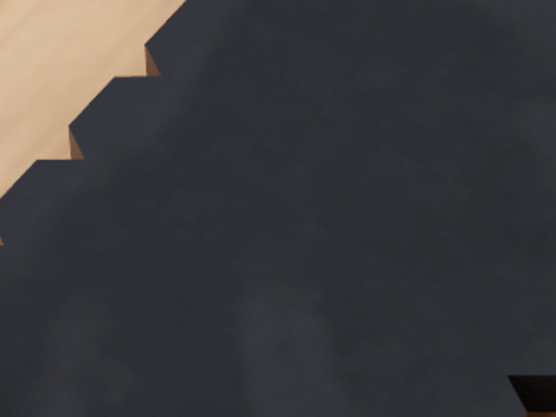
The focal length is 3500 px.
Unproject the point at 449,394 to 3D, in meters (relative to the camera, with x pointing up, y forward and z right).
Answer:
(-0.015, 0.291, 0.014)

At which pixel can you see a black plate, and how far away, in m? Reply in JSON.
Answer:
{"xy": [291, 133], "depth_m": 0.311}

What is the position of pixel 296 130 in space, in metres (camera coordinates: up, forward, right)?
(0.007, 0.311, 0.002)

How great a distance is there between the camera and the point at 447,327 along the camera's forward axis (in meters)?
0.296

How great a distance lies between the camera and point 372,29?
1.048ft

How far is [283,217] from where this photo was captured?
30.5 cm

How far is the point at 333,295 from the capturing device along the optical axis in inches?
11.75

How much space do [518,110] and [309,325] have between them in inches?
1.22

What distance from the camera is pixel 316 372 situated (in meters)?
0.293

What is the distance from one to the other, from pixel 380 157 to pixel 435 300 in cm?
1.7

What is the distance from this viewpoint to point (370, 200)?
0.306 meters

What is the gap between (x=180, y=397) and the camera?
291mm

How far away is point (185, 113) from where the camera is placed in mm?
313
